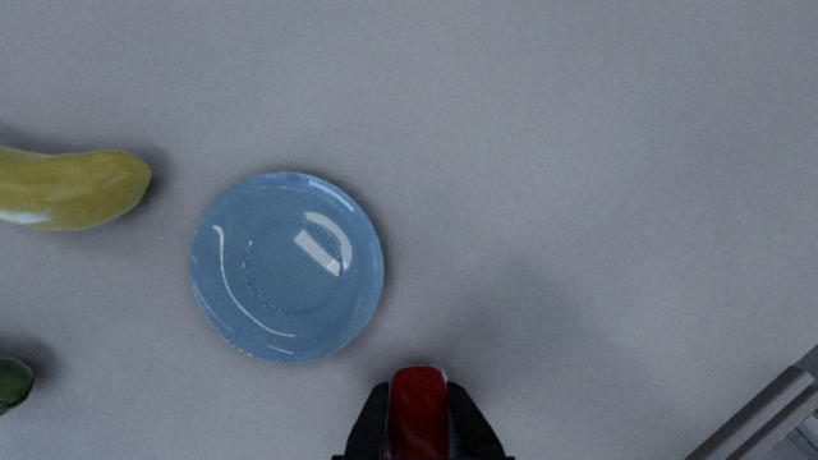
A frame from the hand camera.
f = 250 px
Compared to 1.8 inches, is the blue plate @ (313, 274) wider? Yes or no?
Yes
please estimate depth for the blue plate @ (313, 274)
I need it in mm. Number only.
127
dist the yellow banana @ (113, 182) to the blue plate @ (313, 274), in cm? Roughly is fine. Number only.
9
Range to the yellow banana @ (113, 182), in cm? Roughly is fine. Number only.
10
